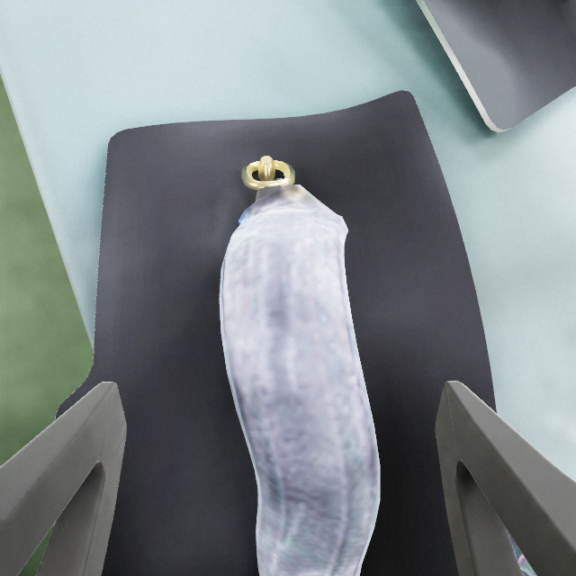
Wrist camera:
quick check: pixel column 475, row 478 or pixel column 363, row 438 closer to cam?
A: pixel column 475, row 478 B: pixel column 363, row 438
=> A: pixel column 475, row 478
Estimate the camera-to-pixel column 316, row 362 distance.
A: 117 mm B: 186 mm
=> A: 117 mm
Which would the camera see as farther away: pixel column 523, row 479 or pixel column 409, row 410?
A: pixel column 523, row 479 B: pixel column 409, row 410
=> B: pixel column 409, row 410
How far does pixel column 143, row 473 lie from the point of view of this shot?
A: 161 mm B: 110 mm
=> A: 161 mm
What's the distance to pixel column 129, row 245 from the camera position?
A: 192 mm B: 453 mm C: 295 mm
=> A: 192 mm
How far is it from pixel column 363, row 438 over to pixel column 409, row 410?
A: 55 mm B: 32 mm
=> A: 55 mm
